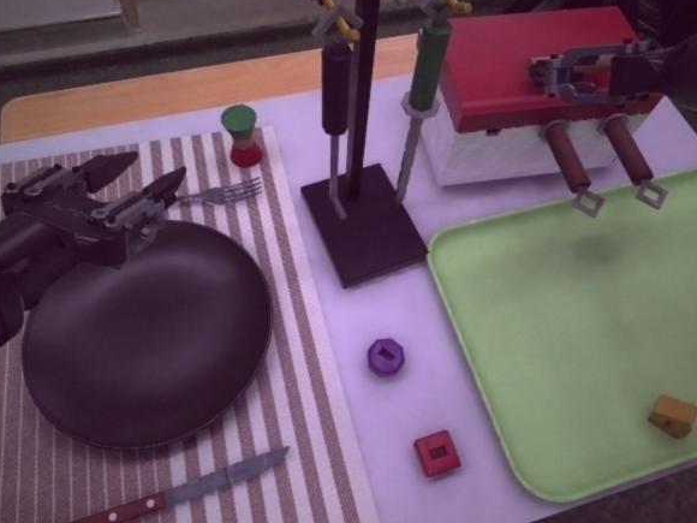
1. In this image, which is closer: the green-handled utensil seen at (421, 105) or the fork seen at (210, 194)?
The green-handled utensil
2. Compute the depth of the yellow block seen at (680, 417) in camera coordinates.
Roughly 0.411 m
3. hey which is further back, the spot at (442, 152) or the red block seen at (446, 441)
The spot at (442, 152)
